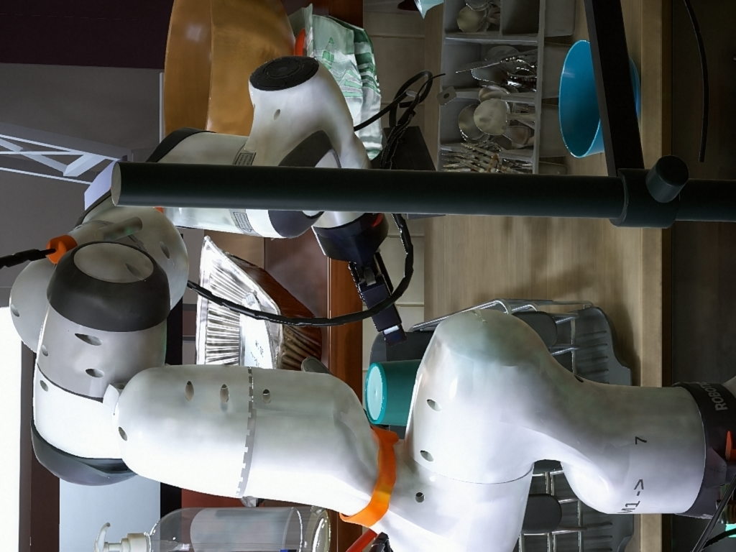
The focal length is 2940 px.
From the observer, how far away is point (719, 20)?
300.4cm

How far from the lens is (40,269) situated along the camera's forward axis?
2.565 m

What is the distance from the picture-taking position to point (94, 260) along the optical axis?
2457mm

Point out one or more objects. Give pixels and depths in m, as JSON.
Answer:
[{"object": "fork", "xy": [497, 164], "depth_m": 3.242}]

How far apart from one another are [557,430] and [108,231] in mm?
434

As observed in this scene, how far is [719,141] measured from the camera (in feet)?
9.843

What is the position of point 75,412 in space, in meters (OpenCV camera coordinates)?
(-0.247, 0.115, 2.482)

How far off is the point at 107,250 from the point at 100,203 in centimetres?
29.3

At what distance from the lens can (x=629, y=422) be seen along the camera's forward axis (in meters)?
2.486

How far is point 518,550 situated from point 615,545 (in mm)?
244

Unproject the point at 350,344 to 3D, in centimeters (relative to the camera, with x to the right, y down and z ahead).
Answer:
(-2.0, 7.9, 338.7)

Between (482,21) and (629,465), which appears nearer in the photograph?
(629,465)

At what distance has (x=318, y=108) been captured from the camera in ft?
9.325

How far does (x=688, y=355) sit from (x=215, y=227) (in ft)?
1.655

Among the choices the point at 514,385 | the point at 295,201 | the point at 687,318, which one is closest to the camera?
the point at 295,201

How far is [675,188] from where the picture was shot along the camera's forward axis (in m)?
2.246

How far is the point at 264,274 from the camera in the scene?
3577mm

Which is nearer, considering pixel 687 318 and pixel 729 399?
pixel 729 399
